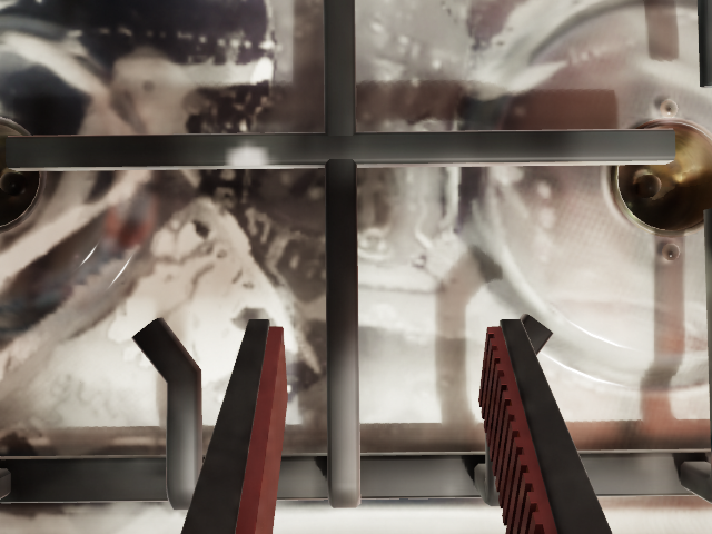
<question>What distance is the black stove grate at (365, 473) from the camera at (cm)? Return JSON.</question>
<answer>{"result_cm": 26.1}</answer>
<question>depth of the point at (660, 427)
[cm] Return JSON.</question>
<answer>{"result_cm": 28.1}</answer>
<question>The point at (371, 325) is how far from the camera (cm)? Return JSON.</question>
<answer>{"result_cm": 28.3}</answer>
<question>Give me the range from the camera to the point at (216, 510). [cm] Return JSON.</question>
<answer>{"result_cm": 11.8}</answer>
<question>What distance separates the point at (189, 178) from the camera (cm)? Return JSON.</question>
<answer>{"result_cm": 28.5}</answer>
